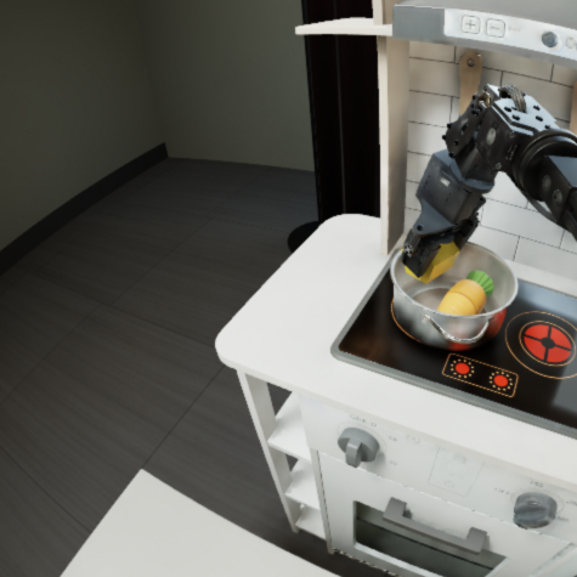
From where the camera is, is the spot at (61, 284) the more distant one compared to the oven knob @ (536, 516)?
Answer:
Yes.
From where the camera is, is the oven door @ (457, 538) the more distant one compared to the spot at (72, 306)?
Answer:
No.
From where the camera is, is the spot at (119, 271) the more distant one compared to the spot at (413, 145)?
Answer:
Yes.
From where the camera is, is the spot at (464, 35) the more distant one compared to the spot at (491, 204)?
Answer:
No.
